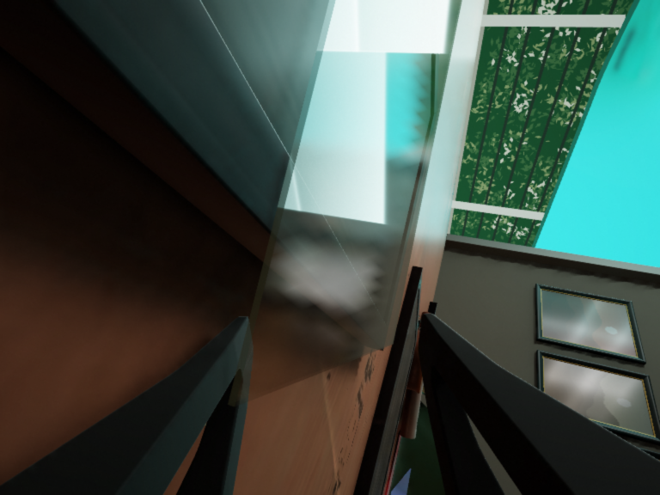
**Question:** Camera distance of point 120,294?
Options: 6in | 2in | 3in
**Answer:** 3in

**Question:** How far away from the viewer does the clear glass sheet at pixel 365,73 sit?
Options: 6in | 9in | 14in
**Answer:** 6in

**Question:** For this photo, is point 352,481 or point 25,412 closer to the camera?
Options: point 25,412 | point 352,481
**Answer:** point 25,412

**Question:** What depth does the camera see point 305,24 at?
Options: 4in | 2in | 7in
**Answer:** 4in

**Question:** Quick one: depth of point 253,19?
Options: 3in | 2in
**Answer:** 3in

